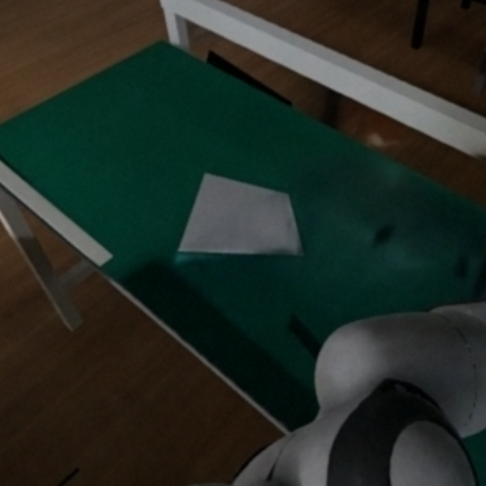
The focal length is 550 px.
How wide is the sheet at (211, 219)?
A) 4.0 inches
B) 14.6 inches
C) 7.6 inches
=> C
Tell me the distance between the camera and the sheet at (211, 219).
A) 88.5 inches
B) 59.5 inches
C) 131.7 inches
D) 40.0 inches
=> D
